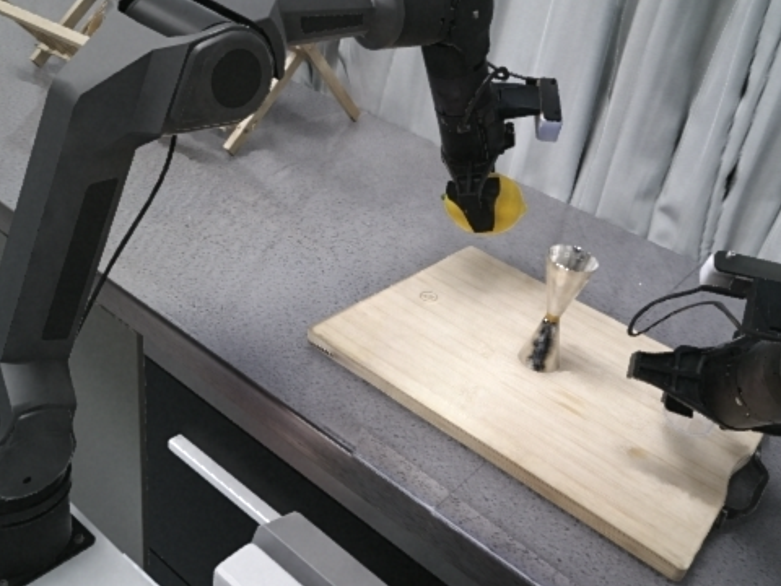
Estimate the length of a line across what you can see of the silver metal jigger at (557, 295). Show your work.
Actual size ≈ 12.1 cm
Opposite edges: (529, 369), (576, 247)
Size in the image = √((576 − 529)² + (369 − 247)²) = 131 px
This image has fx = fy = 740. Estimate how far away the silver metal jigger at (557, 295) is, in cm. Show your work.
Distance from the camera = focal length × actual size / size in the image = 740 × 12.1 / 131 = 68.4 cm
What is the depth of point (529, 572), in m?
0.521
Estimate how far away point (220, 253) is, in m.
0.802
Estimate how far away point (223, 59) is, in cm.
44.0
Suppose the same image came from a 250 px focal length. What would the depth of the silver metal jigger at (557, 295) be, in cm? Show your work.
Distance from the camera = focal length × actual size / size in the image = 250 × 12.1 / 131 = 23.1 cm
